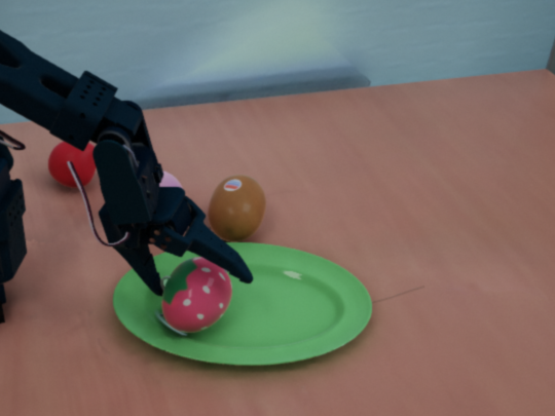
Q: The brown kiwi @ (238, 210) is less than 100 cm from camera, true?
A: Yes.
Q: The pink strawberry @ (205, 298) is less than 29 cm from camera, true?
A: No.
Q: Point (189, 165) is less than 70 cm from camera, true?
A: No.
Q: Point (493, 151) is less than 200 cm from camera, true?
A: Yes.
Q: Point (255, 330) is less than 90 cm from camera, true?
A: Yes.
